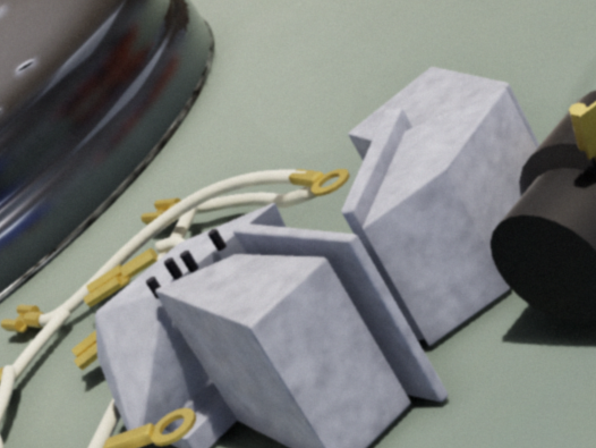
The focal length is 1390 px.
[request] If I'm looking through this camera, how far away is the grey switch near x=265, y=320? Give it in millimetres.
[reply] Approx. 178 mm.
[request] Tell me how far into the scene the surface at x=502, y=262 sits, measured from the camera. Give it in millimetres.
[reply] Approx. 187 mm.
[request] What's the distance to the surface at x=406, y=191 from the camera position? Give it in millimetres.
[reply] Approx. 197 mm.
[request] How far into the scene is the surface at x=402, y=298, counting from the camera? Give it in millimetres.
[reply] Approx. 199 mm.
